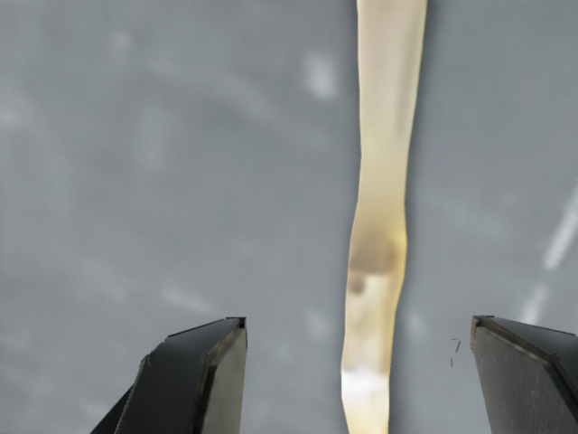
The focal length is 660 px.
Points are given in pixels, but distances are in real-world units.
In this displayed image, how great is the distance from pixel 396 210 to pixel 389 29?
38 millimetres

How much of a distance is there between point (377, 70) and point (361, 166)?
0.021 metres

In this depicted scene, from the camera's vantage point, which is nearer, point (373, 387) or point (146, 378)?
point (146, 378)

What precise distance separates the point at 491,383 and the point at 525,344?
0.045 ft

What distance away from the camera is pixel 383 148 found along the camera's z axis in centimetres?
13.9

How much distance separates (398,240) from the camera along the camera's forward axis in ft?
0.483

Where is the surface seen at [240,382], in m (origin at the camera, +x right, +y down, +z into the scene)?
(-0.007, 0.024, 0.096)

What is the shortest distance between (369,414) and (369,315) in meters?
0.027

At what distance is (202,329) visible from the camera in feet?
0.305

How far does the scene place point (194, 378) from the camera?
0.230 feet

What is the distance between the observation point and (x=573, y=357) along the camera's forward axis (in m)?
0.072

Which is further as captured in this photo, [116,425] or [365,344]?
[365,344]

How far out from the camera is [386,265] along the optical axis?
150 millimetres

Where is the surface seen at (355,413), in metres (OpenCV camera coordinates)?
(0.016, 0.049, 0.163)

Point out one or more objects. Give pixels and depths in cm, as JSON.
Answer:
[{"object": "thin utensil", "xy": [385, 142], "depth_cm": 13.8}]

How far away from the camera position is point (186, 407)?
66 mm

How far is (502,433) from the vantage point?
0.289 feet

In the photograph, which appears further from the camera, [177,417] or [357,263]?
[357,263]
